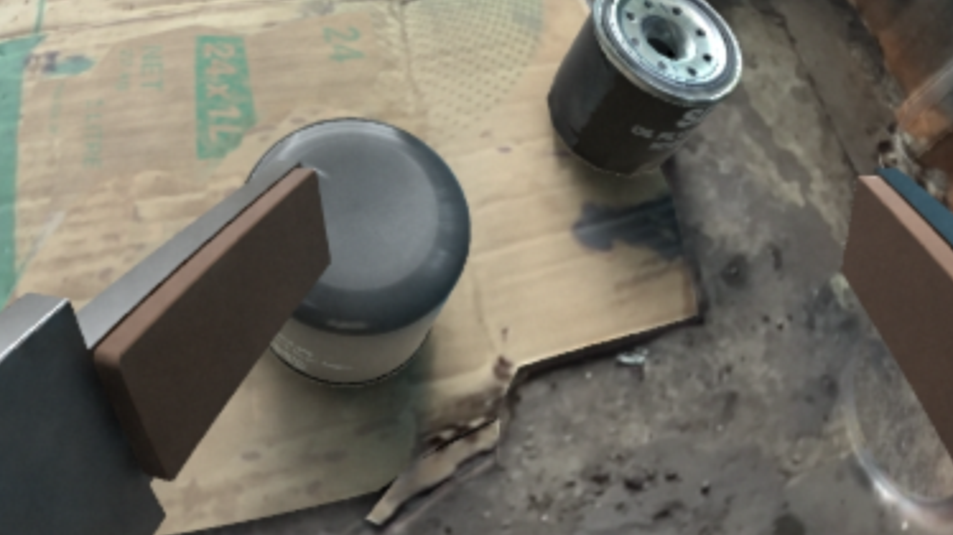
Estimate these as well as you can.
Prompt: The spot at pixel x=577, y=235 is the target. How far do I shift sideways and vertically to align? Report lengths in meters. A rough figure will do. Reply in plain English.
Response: Move 0.01 meters left and 0.08 meters down to align with the spot at pixel x=577, y=235.

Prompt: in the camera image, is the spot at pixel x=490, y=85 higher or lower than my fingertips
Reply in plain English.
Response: The spot at pixel x=490, y=85 is higher in the camera image.

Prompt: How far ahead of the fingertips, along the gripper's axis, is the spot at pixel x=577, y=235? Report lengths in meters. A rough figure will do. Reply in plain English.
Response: Around 0.16 meters forward.

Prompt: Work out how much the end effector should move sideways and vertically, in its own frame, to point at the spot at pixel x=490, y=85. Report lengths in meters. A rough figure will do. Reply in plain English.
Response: The in-plane displacement from the gripper axis to the spot at pixel x=490, y=85 amounts to 0.05 meters left and 0.03 meters down.

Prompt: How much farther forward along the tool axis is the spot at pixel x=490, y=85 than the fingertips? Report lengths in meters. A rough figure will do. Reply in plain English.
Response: Around 0.21 meters to go.

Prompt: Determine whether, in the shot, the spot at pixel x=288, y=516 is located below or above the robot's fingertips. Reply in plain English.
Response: The spot at pixel x=288, y=516 appears below the robot's fingertips in the shot.

